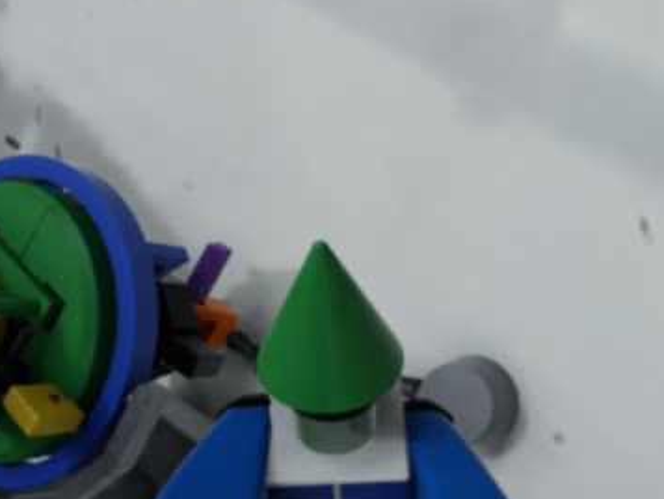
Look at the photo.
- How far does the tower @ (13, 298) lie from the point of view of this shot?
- 0.221 m
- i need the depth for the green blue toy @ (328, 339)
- 0.104 m
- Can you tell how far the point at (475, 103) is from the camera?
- 0.306 m
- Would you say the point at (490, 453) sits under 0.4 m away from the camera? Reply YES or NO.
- YES
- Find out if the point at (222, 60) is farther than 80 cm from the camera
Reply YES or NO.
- NO
